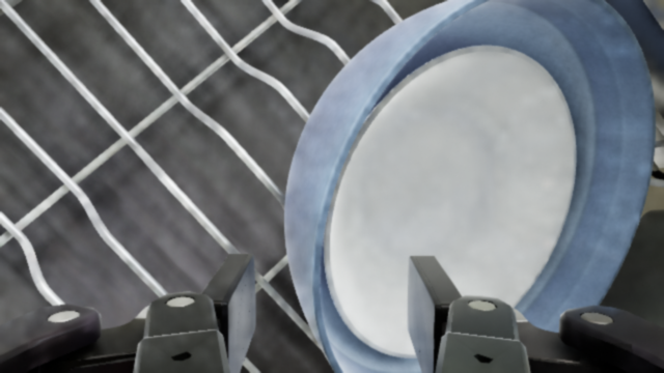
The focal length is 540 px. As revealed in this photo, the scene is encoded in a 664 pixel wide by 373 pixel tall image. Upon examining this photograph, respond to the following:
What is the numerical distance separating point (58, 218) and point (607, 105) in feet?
0.844

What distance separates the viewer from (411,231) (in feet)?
0.840

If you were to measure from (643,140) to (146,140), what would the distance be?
0.229 m

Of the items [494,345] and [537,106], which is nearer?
[494,345]

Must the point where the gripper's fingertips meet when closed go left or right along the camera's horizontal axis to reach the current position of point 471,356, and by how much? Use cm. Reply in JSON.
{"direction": "right", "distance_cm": 1.8}

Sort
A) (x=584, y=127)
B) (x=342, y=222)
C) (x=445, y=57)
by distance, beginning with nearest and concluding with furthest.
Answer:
1. (x=445, y=57)
2. (x=342, y=222)
3. (x=584, y=127)

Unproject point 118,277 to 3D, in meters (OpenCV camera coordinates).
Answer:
(-0.105, 0.045, 0.266)

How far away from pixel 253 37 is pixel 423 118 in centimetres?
8.9

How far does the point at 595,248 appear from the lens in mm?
255

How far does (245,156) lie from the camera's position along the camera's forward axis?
22.1cm

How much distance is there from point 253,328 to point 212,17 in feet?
0.616

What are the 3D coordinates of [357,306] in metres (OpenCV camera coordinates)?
(0.011, 0.050, 0.225)

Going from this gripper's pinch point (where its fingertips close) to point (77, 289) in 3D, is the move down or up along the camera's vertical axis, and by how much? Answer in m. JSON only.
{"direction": "down", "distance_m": 0.022}

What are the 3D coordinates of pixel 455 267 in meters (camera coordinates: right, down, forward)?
(0.062, 0.041, 0.270)

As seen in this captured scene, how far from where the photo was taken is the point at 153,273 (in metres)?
0.271

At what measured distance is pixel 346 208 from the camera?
0.228 metres

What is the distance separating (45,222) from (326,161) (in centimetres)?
17.0

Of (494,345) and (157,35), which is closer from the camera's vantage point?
(494,345)

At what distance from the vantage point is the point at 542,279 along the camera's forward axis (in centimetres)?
26.6

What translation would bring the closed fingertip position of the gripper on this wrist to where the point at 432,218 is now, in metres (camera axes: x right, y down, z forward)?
(0.048, -0.012, 0.112)

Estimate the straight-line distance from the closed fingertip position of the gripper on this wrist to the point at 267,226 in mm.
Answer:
142

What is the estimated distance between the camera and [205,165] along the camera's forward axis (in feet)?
0.908

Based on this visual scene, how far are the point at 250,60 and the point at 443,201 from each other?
0.123 m

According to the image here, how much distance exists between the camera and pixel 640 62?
20.9cm

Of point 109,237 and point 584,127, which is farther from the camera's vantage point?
point 584,127

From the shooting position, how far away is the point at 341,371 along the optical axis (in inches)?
6.96

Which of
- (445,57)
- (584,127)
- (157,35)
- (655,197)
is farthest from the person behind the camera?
(655,197)
